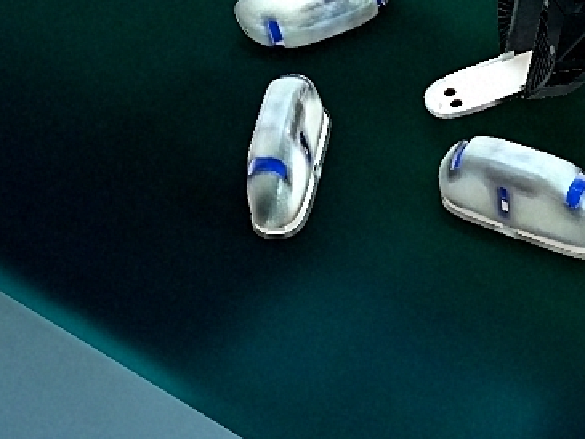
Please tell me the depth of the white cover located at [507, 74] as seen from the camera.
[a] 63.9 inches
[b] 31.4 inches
[b]
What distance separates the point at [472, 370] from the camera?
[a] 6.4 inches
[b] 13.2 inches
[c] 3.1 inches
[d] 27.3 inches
[d]
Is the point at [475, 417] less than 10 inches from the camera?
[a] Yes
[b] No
[b]
